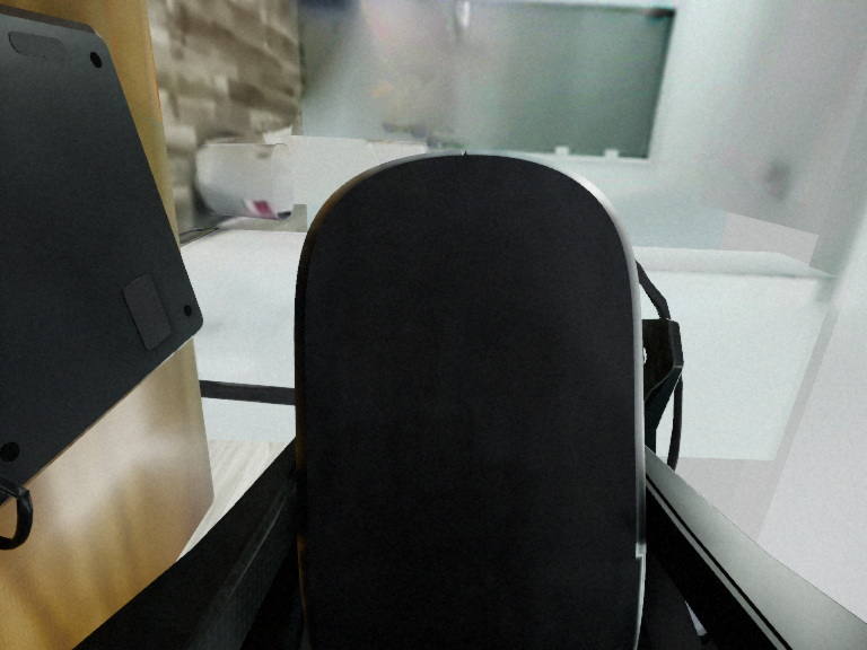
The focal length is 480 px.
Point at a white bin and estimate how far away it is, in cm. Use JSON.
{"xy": [228, 192], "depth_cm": 184.1}
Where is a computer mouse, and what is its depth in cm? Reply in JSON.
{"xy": [510, 447], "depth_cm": 7.6}
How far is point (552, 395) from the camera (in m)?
0.076
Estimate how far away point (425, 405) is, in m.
0.076
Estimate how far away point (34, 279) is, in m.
0.139
